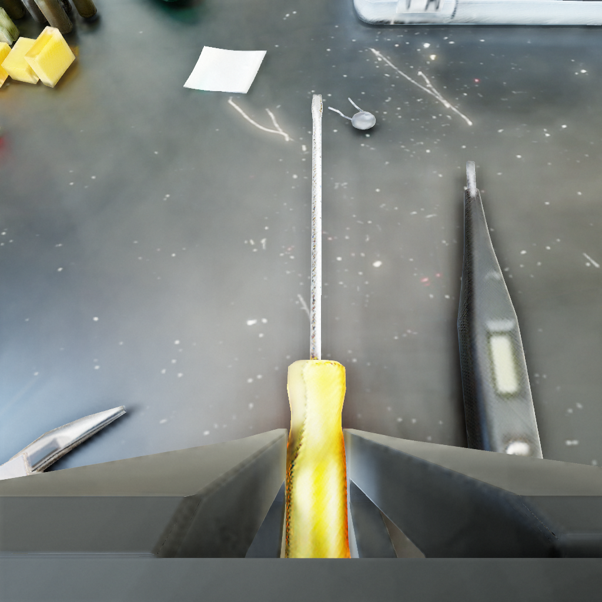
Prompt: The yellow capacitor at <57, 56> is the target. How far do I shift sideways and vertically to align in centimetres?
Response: 10.8 cm to the left and 13.8 cm up

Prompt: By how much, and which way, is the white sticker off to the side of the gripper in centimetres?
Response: 3.6 cm to the left

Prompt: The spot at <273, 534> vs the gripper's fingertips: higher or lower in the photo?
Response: lower

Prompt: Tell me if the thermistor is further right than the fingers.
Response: yes

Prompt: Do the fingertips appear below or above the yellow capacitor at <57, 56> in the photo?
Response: below

